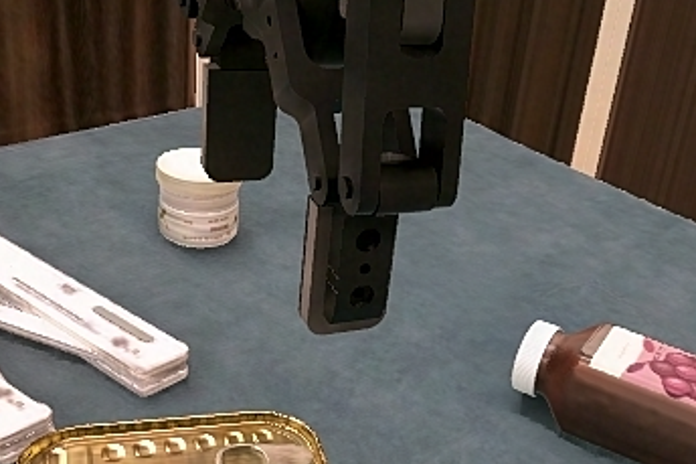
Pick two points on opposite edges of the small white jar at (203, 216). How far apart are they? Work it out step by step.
Real size ≈ 4.9 cm
Edges: (157, 214), (238, 219)
Size in pixels = sqrt((238 - 157)^2 + (219 - 214)^2) = 81 px
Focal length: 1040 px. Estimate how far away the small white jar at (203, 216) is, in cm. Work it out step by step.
Distance = focal length * real size / size in pixels = 1040 * 4.9 / 81 = 62.9 cm
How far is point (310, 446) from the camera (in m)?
0.373
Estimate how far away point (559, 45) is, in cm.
130.4
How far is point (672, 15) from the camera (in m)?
1.306
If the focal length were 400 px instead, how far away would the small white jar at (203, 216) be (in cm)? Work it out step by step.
Distance = focal length * real size / size in pixels = 400 * 4.9 / 81 = 24.2 cm
